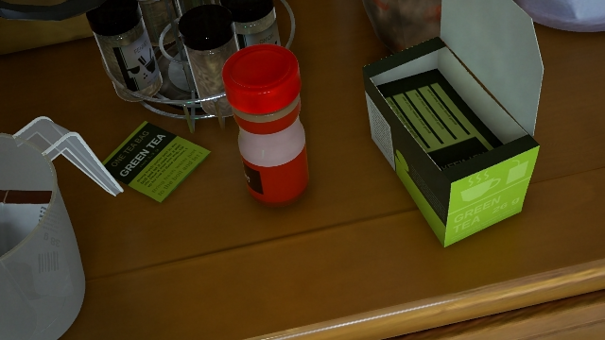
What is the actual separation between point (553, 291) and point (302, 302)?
0.183 m

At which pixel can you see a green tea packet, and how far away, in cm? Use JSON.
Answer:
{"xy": [163, 171], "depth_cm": 67.3}

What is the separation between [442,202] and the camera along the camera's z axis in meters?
0.558

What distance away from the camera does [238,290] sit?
1.928 ft

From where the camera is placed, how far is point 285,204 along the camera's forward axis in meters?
0.632

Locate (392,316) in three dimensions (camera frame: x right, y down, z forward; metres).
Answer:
(0.064, 0.104, 0.565)

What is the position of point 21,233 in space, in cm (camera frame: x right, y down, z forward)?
(-20.3, 4.6, 57.5)

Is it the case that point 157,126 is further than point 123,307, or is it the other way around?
point 157,126

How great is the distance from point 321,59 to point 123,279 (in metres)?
0.282

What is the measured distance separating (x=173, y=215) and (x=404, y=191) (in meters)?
0.186

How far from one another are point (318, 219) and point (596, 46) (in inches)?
12.24

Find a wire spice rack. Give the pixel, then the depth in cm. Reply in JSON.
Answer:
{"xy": [175, 96], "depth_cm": 72.8}

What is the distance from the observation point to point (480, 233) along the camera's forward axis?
1.961 feet

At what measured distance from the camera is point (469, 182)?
0.537 metres

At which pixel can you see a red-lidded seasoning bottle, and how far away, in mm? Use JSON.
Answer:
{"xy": [263, 164], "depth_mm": 594}

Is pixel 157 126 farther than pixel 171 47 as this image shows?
No

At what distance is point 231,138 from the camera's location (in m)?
0.694

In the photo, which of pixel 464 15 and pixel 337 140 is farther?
pixel 337 140

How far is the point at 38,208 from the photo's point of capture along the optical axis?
1.853 feet

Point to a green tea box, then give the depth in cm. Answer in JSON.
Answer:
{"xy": [436, 103], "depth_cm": 62.1}

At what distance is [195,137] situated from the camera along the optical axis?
70.0cm
